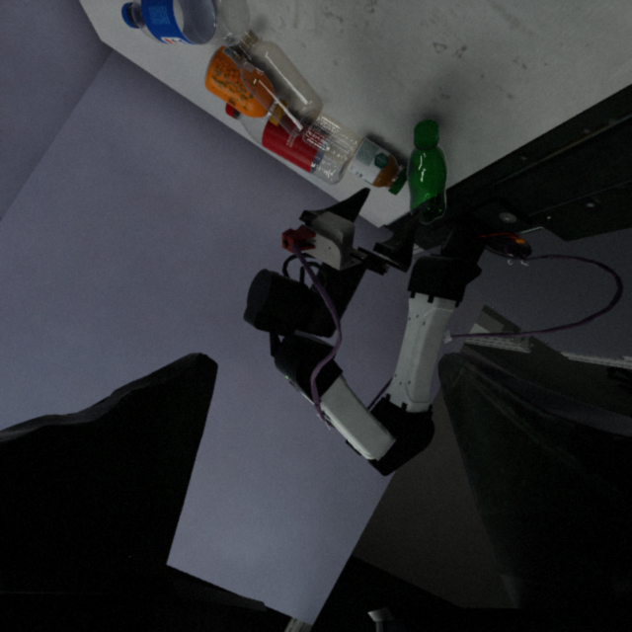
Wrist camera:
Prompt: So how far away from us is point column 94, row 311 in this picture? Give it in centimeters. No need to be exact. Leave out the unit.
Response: 79

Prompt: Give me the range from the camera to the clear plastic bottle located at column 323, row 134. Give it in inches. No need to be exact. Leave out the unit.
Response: 21

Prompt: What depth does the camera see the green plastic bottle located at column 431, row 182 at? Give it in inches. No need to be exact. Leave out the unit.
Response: 19

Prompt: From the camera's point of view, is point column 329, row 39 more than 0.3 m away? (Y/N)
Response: Y

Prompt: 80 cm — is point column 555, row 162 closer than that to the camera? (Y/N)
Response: Y

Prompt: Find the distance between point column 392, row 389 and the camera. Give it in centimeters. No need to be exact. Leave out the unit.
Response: 63

